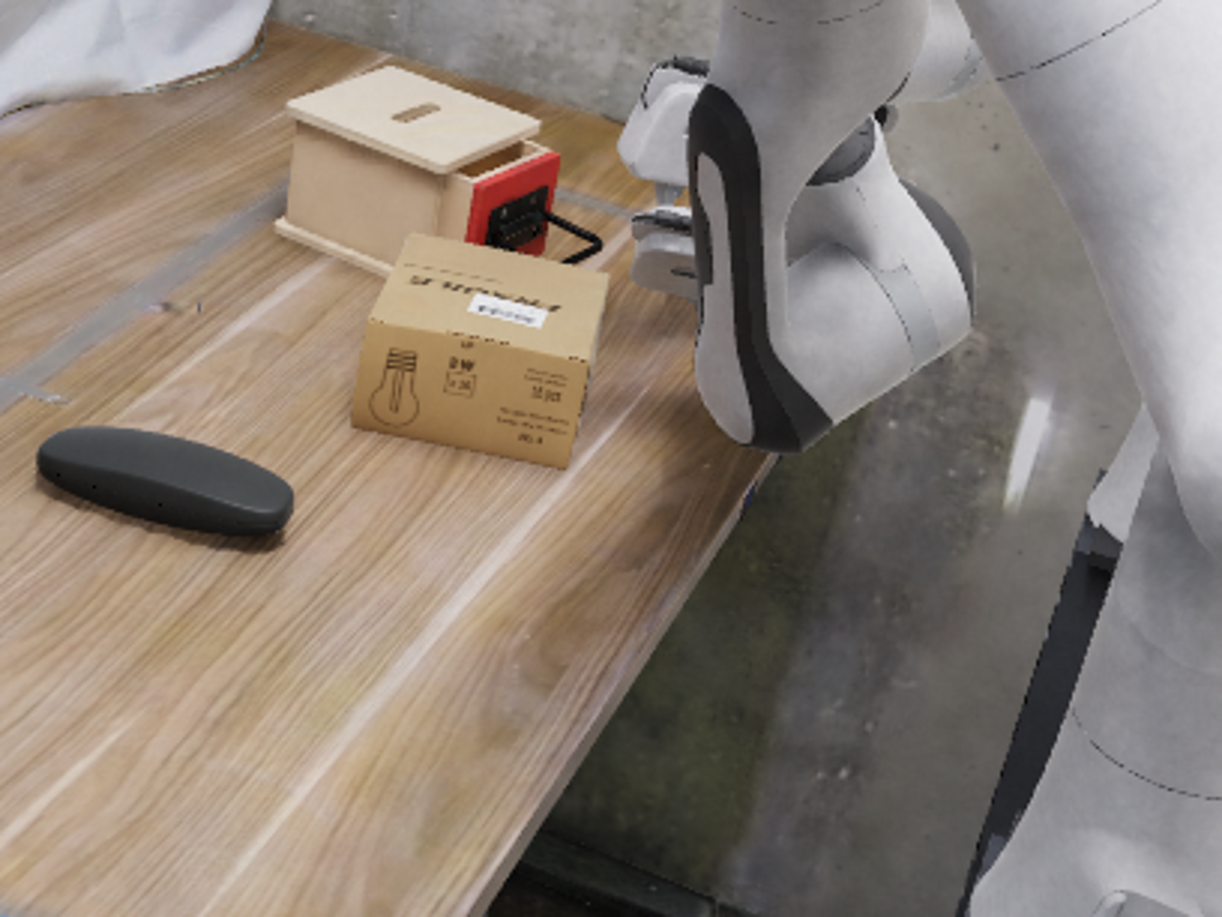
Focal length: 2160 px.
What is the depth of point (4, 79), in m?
1.84
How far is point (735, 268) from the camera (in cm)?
120.7
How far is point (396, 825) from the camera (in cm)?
112.1
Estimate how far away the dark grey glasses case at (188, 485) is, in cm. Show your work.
True span: about 16.2 cm
Edge pixels: (39, 448), (293, 511)
Span in the image = sqrt((293 - 39)^2 + (511 - 448)^2) = 262 px
Depth = focal length * true span / span in the image = 2160 * 16.2 / 262 = 133.6 cm
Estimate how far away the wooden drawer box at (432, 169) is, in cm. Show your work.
True span: about 21.3 cm
Edge pixels: (291, 178), (560, 161)
Span in the image = sqrt((560 - 291)^2 + (178 - 161)^2) = 270 px
Depth = focal length * true span / span in the image = 2160 * 21.3 / 270 = 170.4 cm
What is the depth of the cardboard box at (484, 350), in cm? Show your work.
True span: about 15.3 cm
Edge pixels: (365, 326), (592, 372)
Span in the image = sqrt((592 - 365)^2 + (372 - 326)^2) = 232 px
Depth = focal length * true span / span in the image = 2160 * 15.3 / 232 = 142.4 cm
